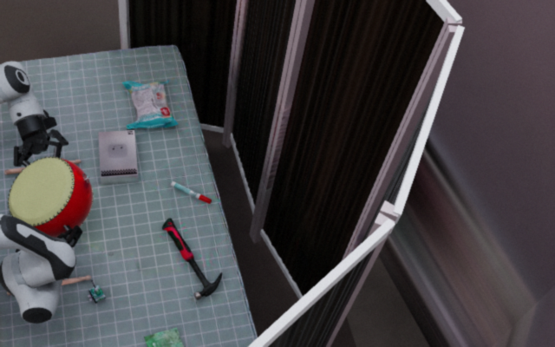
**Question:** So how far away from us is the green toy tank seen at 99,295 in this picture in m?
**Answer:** 2.12 metres.

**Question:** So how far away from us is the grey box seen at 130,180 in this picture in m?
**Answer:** 2.35 metres.

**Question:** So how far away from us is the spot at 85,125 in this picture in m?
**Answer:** 2.46 metres.

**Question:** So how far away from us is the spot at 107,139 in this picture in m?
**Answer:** 2.39 metres.

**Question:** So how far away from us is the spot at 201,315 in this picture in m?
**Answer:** 2.15 metres.

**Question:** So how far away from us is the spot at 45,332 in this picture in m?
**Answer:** 2.07 metres.

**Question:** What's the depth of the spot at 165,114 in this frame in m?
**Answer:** 2.48 metres.

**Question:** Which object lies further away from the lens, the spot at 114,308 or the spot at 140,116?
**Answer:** The spot at 140,116.

